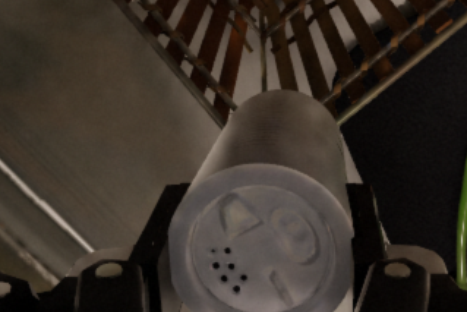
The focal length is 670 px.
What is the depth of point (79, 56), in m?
0.365
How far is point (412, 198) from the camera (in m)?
0.383
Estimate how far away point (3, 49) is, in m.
0.363
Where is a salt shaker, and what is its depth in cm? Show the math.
Position in the image: (264, 260)
Opposite edges: (169, 223), (349, 209)
Apparent span = sqrt((349 - 169)**2 + (223 - 209)**2) = 181 px
Actual span ~ 3.8 cm
Depth = focal length * actual span / apparent span = 670 * 3.8 / 181 = 14.1 cm
